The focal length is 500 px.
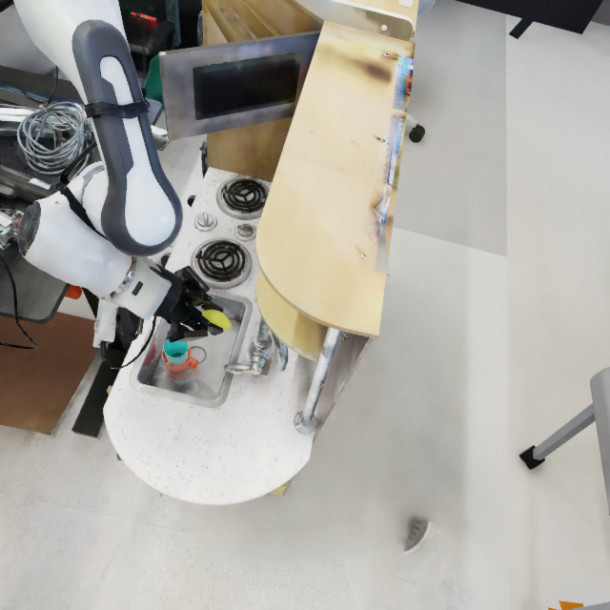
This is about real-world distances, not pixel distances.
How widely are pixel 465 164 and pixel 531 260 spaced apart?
555 mm

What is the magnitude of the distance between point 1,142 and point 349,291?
2.740 ft

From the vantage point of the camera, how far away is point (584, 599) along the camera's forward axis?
1.368 meters

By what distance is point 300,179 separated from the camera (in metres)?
0.677

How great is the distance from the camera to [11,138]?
1.005m

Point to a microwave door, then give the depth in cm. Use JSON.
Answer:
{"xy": [198, 96], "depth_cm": 89.1}

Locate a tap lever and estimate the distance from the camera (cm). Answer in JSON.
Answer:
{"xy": [231, 369], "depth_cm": 93.8}

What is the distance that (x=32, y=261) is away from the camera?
62.6 centimetres

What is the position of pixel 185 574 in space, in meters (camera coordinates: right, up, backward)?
(-0.305, -0.686, -1.265)

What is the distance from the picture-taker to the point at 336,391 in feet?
2.421

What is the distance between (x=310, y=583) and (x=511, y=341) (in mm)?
1058

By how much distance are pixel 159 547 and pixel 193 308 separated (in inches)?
31.97

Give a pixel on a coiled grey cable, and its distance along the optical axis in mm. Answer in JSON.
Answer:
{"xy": [71, 112], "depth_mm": 990}

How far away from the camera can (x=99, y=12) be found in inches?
20.94

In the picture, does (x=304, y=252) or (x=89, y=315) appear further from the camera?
(x=89, y=315)

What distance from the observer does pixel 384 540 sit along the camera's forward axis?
1373 mm

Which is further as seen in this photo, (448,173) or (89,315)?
(448,173)

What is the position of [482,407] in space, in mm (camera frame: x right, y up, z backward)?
(584, -336, -1629)

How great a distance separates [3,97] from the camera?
1.076 meters

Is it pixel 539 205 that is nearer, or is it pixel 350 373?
pixel 350 373
